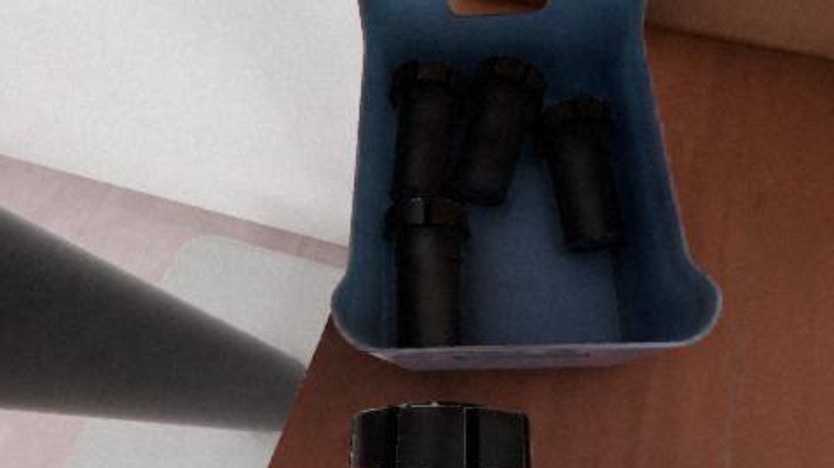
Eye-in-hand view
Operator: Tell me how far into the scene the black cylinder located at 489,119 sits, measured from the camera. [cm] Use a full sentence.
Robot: The depth at the black cylinder located at 489,119 is 31.6 centimeters.
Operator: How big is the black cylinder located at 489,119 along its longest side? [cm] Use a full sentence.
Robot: The longest side of the black cylinder located at 489,119 is approximately 8.5 centimeters.
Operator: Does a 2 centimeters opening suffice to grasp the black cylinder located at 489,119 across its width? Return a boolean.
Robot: False
